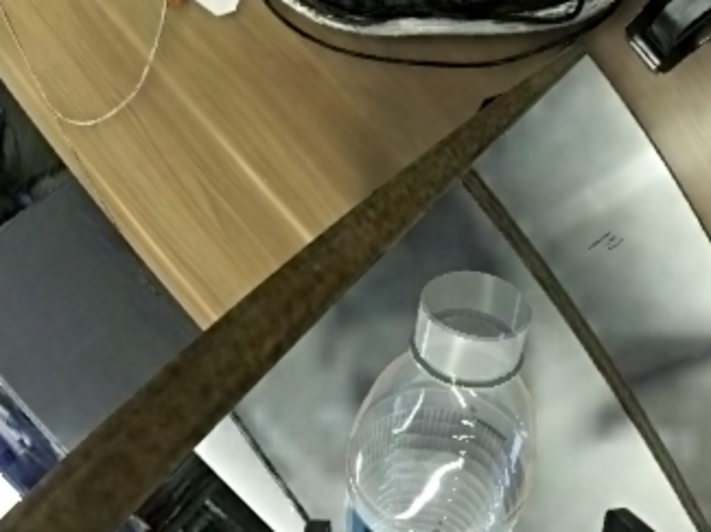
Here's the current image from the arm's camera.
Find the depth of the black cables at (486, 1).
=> About 390 mm
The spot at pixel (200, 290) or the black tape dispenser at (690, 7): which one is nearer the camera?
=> The black tape dispenser at (690, 7)
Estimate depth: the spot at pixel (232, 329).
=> About 90 mm
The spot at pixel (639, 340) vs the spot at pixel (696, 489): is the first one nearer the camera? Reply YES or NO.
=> NO
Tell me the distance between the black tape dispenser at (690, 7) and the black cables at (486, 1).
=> About 158 mm
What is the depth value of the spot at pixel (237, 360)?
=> About 88 mm
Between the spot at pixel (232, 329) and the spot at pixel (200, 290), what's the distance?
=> About 753 mm
